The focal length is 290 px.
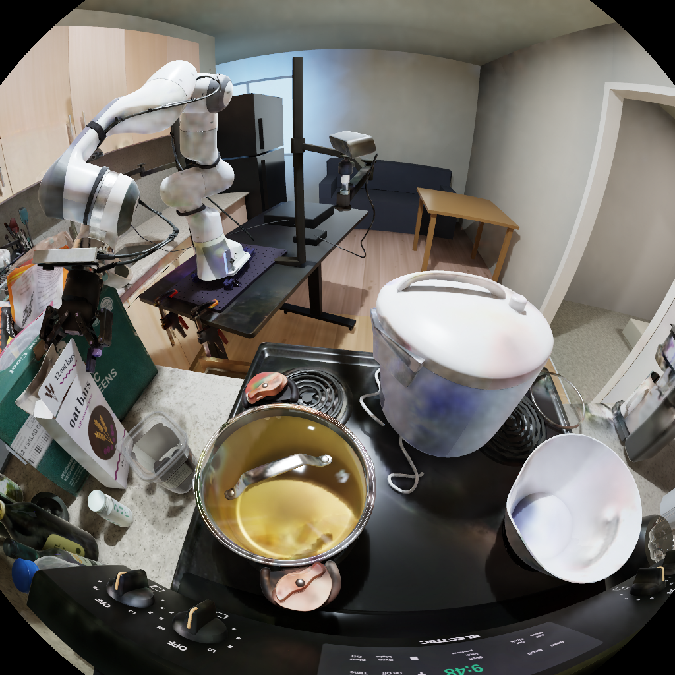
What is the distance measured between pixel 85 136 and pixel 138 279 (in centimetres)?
98.1

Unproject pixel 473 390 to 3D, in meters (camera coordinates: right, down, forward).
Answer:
(0.169, 0.066, 0.330)

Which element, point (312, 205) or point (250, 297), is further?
point (312, 205)

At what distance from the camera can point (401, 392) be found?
426mm

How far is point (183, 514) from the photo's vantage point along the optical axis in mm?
421

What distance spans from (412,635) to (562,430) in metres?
0.525

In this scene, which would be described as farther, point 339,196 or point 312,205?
point 312,205

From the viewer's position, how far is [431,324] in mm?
361

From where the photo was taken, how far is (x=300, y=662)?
119 millimetres

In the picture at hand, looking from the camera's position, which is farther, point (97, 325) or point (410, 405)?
point (97, 325)

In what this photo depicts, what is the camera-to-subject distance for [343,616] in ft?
0.914

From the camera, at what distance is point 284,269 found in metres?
1.080

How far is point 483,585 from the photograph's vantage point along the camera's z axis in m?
0.299

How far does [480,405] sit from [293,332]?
1843 millimetres

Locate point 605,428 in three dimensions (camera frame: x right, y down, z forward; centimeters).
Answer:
(73.9, 25.0, 53.0)

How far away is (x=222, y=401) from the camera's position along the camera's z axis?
2.051ft

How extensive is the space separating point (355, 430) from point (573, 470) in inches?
17.03

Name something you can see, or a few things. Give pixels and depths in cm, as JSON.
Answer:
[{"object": "white rice cooker", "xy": [438, 333], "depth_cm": 35.1}, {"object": "white box", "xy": [93, 431], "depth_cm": 36.0}, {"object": "white bowl", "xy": [554, 519], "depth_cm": 35.0}]
